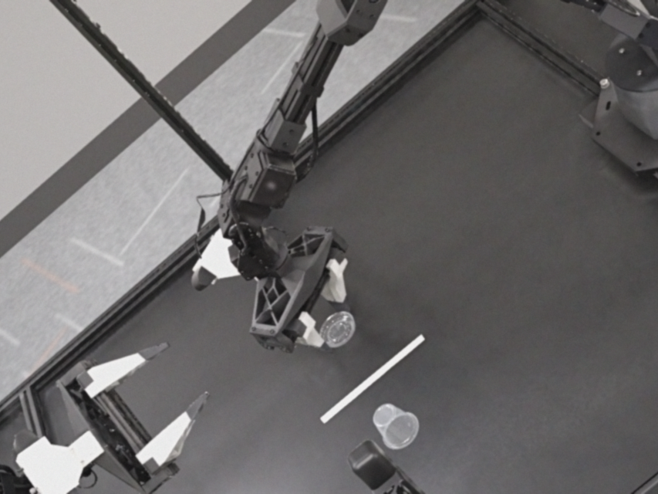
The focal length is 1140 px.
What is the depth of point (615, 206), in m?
1.224
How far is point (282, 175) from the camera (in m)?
1.132
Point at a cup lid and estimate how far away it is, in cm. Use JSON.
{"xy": [336, 329], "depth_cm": 133.8}
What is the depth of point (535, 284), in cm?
122.3
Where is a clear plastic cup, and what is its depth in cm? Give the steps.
Position in the image: (399, 423)
Opposite edges: (373, 418), (414, 437)
Apparent size = sqrt((414 - 373)^2 + (437 - 418)^2) = 45 px
Actual size: about 4.8 cm
Distance from the camera = focal length * actual size / apparent size = 1140 * 4.8 / 45 = 121.6 cm
